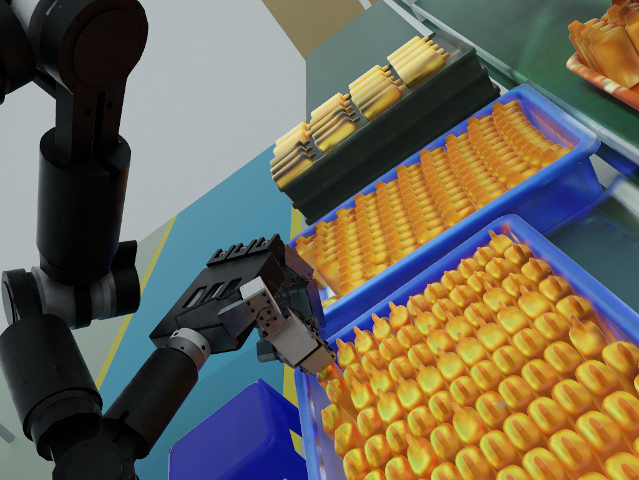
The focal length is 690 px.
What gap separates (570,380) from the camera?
1.767ft

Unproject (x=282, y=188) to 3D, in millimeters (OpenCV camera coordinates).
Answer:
(-64, -88, 1184)

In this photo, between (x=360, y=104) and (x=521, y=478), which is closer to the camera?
(x=521, y=478)

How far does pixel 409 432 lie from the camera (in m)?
0.61

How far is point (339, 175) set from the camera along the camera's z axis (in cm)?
117.8

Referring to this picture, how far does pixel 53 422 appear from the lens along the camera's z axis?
60.2 centimetres

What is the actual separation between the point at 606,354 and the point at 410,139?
0.69 m

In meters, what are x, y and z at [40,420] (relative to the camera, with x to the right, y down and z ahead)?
(-0.246, 0.159, 0.611)

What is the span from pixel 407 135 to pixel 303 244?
25.4 centimetres

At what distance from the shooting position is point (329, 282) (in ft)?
3.36

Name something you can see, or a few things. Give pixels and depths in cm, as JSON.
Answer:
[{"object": "orange-brown tray", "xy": [621, 93], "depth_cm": 78.4}]

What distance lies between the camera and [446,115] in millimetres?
1150

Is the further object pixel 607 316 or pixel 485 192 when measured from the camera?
pixel 485 192

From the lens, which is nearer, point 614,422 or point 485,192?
point 614,422

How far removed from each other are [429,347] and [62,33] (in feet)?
1.43

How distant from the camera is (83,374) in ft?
2.14

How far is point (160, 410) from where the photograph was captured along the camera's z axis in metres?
0.59

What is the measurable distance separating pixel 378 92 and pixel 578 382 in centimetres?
74.4
